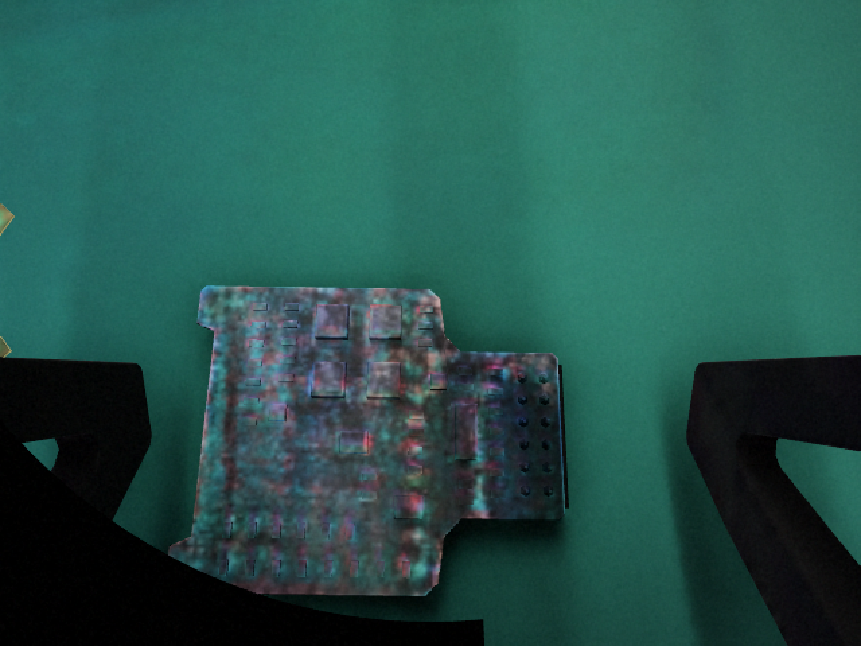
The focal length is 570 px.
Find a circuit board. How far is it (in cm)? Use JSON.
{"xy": [341, 374], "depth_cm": 10.3}
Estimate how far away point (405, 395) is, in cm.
10.5
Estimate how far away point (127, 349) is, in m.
0.11
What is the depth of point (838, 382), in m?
0.06
